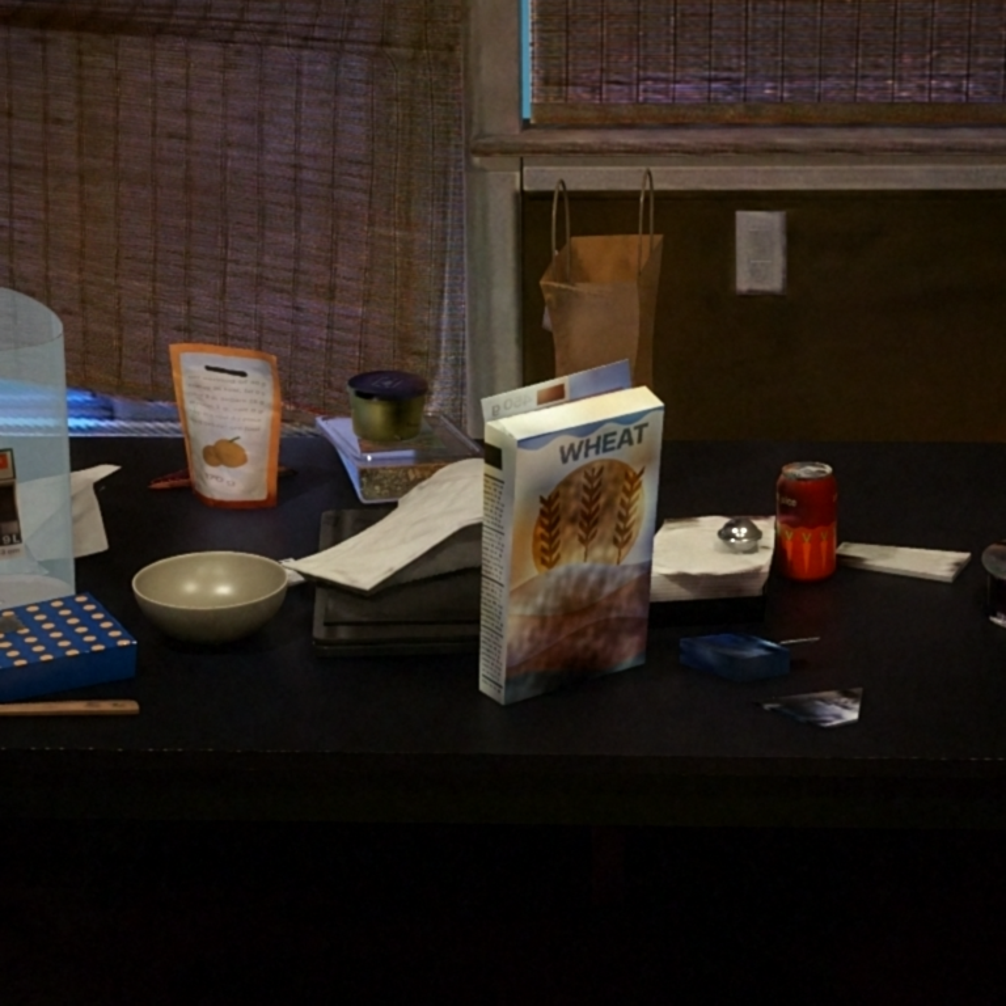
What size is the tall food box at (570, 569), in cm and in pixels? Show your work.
Actual size ≈ 31.9 cm
Edges: (570, 684), (572, 374)
Apparent size = √((572 - 570)² + (684 - 374)²) = 310 px
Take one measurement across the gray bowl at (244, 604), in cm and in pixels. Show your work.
Actual size ≈ 15.5 cm
Edges: (136, 597), (284, 597)
Apparent size = 284 - 136 = 148 px
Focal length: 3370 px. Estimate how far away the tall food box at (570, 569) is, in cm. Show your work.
Distance from the camera = focal length × actual size / apparent size = 3370 × 31.9 / 310 = 346.8 cm
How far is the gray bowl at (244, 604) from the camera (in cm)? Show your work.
Distance from the camera = focal length × actual size / apparent size = 3370 × 15.5 / 148 = 352.9 cm
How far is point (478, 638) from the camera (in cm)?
351.6
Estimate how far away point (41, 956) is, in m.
4.523
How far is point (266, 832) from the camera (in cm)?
487.4
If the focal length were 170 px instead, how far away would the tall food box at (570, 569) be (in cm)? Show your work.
Distance from the camera = focal length × actual size / apparent size = 170 × 31.9 / 310 = 17.5 cm
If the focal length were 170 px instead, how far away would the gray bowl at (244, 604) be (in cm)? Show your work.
Distance from the camera = focal length × actual size / apparent size = 170 × 15.5 / 148 = 17.8 cm
